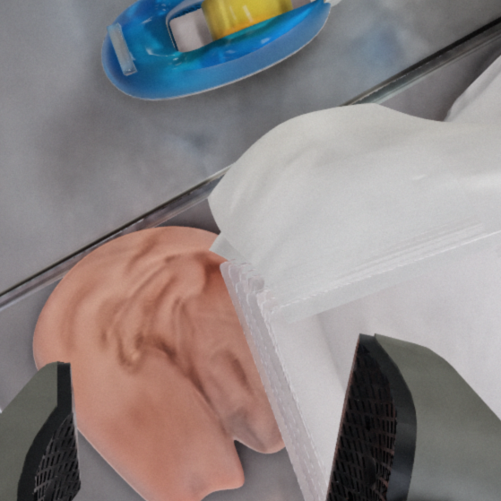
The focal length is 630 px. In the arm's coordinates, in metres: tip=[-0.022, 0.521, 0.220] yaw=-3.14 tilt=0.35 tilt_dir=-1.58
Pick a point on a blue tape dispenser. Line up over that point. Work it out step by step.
Blue tape dispenser: pixel (159, 53)
Spot straight below the gripper: (216, 211)
Offset right in the picture ≈ -0.028 m
Offset up in the picture ≈ 0.078 m
Picture right, in the arm's axes = (cos(yaw), sin(yaw)) = (cos(-3.14), sin(-3.14)) = (-1.000, -0.002)
Picture up, in the arm's axes = (-sin(yaw), cos(yaw)) = (0.002, -1.000)
Move = offset right × picture right + offset up × picture up = -0.028 × (-1.000, -0.002) + 0.078 × (0.002, -1.000) = (0.028, -0.078) m
Target = tip + move = (-0.022, 0.521) + (0.028, -0.078) = (0.006, 0.443) m
Length of the move = √(0.028² + (-0.078)²) = 0.083 m
Lined up to begin with (within 0.02 m)? 0.083 ≥ 0.02, so no
